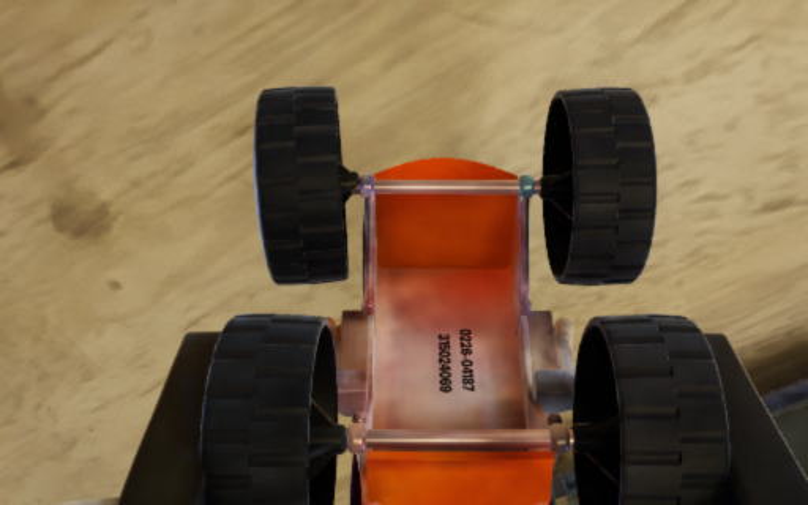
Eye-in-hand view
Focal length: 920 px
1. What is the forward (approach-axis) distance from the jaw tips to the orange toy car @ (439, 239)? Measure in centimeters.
2.6cm
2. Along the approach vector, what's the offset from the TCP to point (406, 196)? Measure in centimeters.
2.4cm
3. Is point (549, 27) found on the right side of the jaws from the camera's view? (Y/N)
Y
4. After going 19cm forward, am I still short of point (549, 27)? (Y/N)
N
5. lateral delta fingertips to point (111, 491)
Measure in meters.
Left by 0.084m
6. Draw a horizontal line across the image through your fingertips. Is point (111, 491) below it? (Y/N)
Y
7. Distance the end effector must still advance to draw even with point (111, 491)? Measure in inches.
3.5in
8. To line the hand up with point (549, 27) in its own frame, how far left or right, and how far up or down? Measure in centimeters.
Right by 2.2cm, then up by 2.4cm
